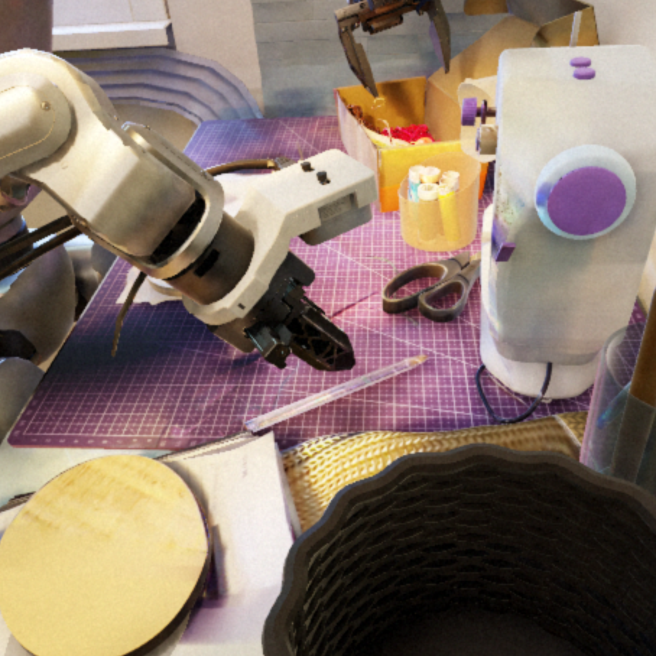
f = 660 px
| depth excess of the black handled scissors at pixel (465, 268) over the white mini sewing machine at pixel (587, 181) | 0.217 m |
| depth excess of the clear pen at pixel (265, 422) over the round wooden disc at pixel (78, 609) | 0.115 m |
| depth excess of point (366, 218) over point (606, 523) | 0.104 m |
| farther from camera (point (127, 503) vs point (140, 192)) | point (127, 503) |
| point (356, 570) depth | 0.278 m |
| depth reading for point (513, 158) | 0.376 m |
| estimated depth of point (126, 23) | 0.965 m |
